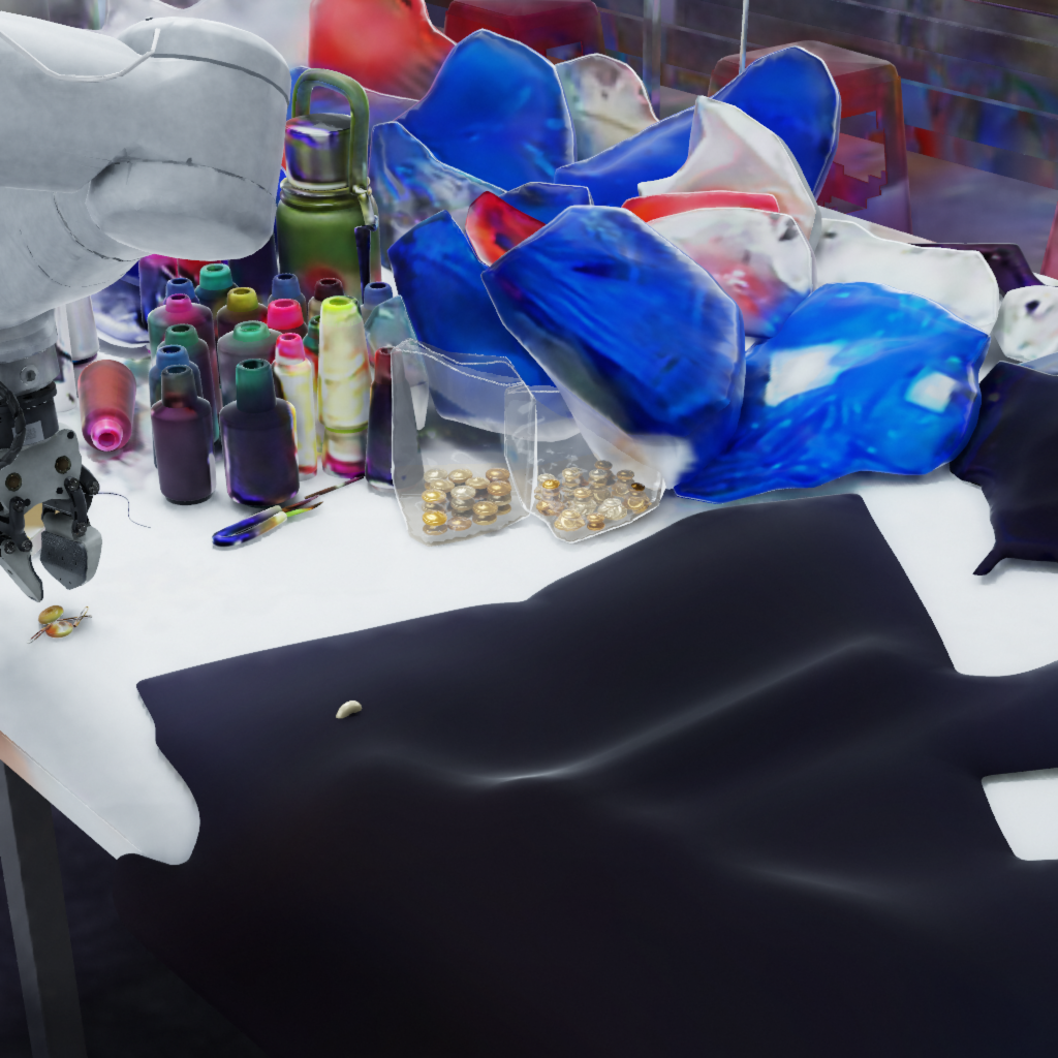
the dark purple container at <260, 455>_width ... 0.06 m
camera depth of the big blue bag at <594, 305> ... 1.56 m
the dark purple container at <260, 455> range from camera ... 1.61 m
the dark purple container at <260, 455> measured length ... 0.12 m
